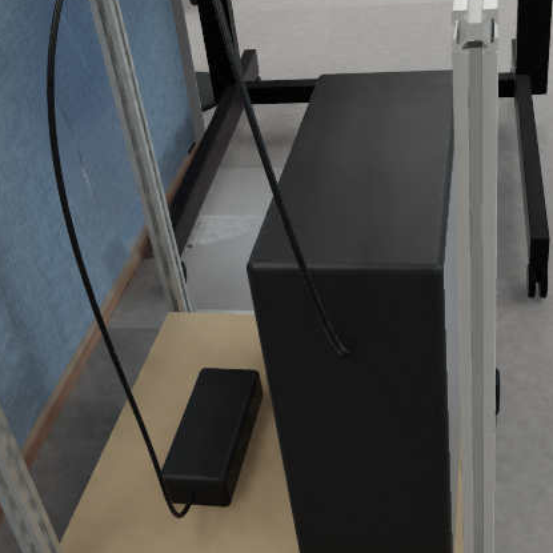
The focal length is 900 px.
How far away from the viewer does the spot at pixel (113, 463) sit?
about 33.0 in
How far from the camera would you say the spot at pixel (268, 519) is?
about 30.0 in
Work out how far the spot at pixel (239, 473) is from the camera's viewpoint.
about 31.4 in
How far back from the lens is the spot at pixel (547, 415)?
about 40.2 in
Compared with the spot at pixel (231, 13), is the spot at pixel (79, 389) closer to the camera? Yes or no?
yes
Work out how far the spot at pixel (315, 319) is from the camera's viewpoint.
about 22.0 in
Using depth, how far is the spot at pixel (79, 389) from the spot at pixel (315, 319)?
about 26.1 in
